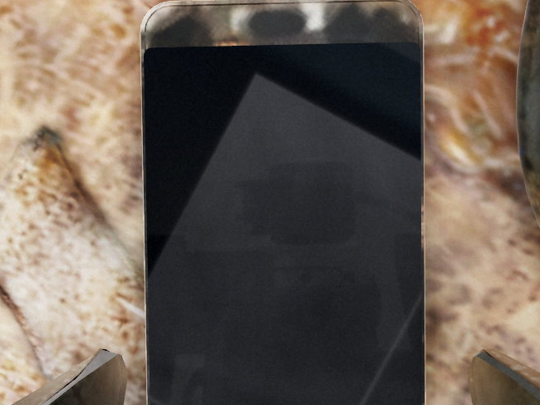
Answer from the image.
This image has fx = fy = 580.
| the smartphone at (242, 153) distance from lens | 14.7 cm |
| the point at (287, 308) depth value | 14.6 cm |
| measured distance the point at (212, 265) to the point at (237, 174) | 2.4 cm |
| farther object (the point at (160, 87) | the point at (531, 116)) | The point at (160, 87) |
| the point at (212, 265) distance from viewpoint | 14.7 cm |
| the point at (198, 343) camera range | 14.7 cm |
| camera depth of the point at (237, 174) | 14.7 cm |
